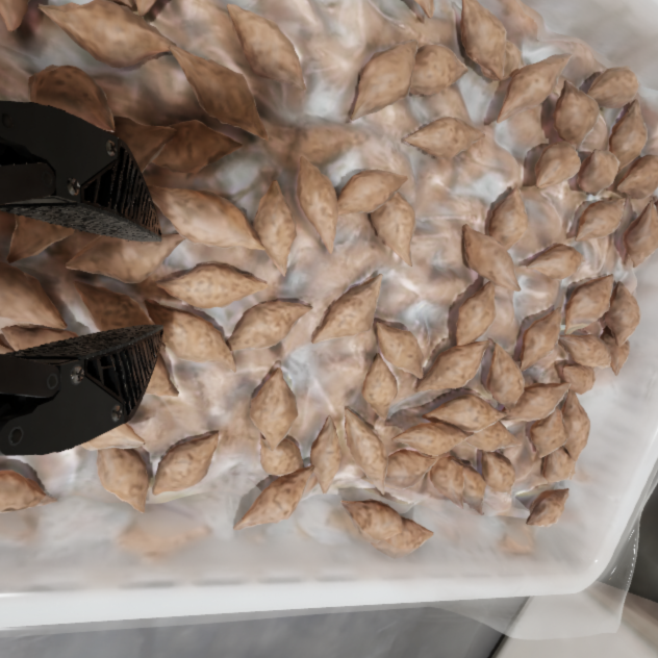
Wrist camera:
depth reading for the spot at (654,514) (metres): 0.53
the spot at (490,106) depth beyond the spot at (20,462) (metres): 0.05
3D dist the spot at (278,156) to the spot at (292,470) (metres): 0.19
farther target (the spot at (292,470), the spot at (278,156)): spot at (292,470)
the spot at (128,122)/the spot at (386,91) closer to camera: spot at (128,122)
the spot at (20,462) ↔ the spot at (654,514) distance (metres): 0.62
